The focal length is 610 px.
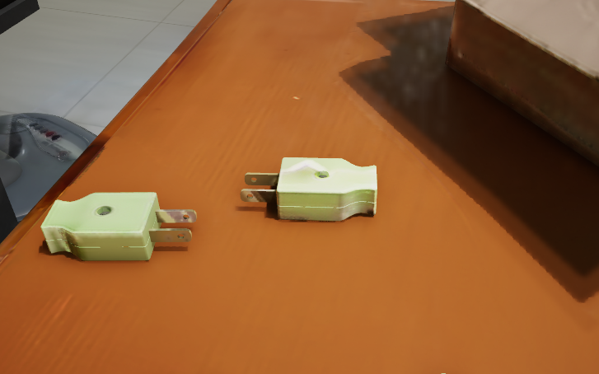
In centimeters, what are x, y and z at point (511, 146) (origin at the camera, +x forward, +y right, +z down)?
(31.6, 11.0, -2.1)

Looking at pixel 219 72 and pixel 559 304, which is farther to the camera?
pixel 219 72

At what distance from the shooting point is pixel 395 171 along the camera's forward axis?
11.82 inches

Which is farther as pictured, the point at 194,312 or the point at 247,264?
the point at 247,264

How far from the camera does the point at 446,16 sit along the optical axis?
1.517 feet

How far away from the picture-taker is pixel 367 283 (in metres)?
0.239

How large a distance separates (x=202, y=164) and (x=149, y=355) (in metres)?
0.120

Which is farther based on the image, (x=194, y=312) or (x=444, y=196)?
(x=444, y=196)

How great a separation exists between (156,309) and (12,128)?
3.748 ft

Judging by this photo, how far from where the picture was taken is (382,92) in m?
0.367

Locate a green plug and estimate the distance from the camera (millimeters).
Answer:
[329,183], 266 millimeters

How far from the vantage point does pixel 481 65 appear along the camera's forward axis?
361mm

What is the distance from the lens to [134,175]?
0.997ft

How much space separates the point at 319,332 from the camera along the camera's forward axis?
8.67 inches

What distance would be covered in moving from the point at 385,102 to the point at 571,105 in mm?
101

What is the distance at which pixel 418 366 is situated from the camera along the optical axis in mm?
207

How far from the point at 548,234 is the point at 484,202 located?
3.2cm

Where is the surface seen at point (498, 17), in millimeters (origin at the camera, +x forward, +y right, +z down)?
(264, 87, -74)
